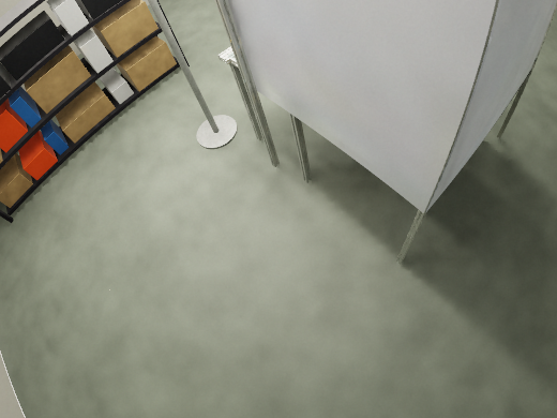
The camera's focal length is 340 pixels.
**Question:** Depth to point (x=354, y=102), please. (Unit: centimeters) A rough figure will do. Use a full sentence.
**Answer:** The range from the camera to point (x=354, y=102) is 112 centimeters.

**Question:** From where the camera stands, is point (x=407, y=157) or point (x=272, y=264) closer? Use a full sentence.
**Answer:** Between point (x=407, y=157) and point (x=272, y=264), the one closer to the camera is point (x=407, y=157).

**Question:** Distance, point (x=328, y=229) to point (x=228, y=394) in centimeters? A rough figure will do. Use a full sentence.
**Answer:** The distance of point (x=328, y=229) from point (x=228, y=394) is about 110 centimeters.

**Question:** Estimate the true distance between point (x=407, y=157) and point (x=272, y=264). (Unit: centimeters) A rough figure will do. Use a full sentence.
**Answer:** Between point (x=407, y=157) and point (x=272, y=264), the distance is 111 centimeters.

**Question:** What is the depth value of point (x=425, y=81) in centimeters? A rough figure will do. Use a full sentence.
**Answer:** The camera's distance to point (x=425, y=81) comes out to 78 centimeters.

